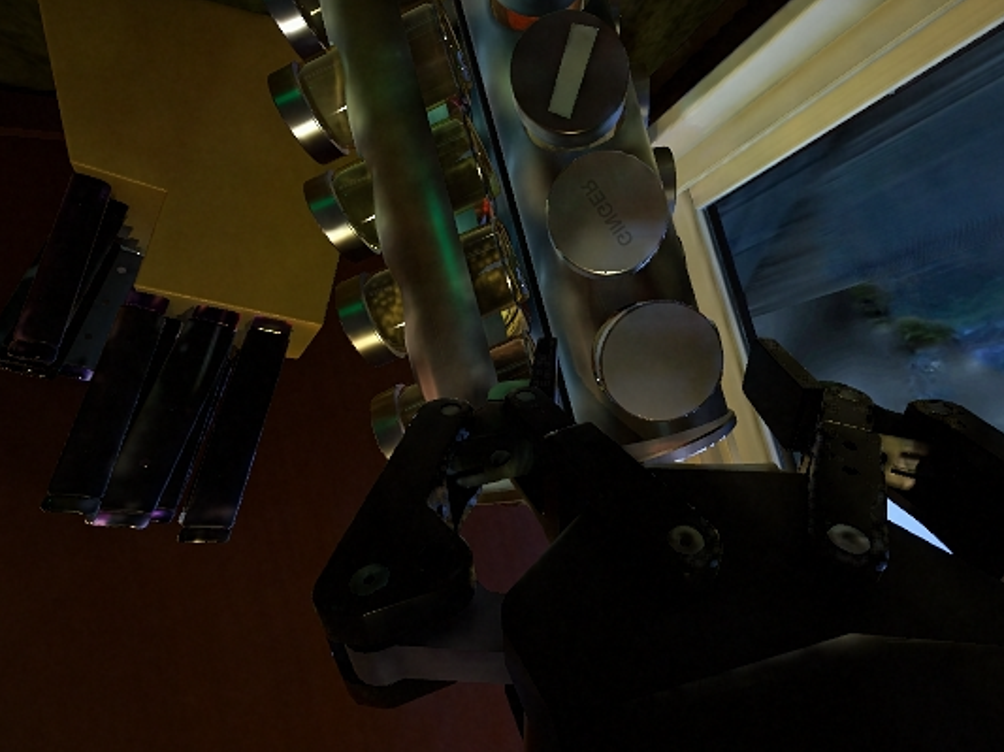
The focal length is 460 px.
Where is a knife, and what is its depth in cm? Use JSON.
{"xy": [259, 368], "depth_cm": 25.7}
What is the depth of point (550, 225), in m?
0.165
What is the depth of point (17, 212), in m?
0.298
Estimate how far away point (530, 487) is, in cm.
12.0
